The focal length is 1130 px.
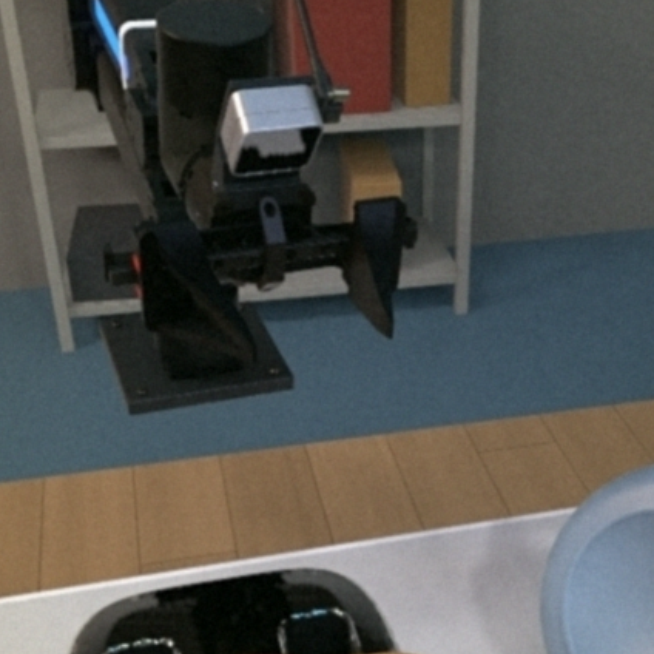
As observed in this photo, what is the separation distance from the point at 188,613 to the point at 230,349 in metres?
0.17

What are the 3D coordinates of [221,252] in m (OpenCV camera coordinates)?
(-0.055, -0.039, 0.607)

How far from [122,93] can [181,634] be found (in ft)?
1.41

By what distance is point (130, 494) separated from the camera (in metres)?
2.32

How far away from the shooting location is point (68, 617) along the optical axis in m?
0.91

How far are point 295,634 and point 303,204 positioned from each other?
241 mm

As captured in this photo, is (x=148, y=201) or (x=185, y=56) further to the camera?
(x=148, y=201)

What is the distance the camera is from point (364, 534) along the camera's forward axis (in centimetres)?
217.1

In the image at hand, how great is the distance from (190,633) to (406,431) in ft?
6.19

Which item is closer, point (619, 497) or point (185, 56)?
point (185, 56)

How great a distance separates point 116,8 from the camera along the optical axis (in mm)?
820

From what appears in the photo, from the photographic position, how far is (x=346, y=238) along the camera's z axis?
62.6cm

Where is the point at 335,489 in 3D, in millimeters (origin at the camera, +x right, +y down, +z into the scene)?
(17, 333, 2304)

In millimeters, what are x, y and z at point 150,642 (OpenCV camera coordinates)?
(-96, 172, 616)

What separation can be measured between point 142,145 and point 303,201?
0.455ft

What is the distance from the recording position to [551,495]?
225.8 cm

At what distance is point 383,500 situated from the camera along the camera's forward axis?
226.5cm

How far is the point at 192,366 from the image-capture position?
81.7 cm

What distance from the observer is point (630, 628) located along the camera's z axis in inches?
28.98

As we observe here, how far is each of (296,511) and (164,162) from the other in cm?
161.8
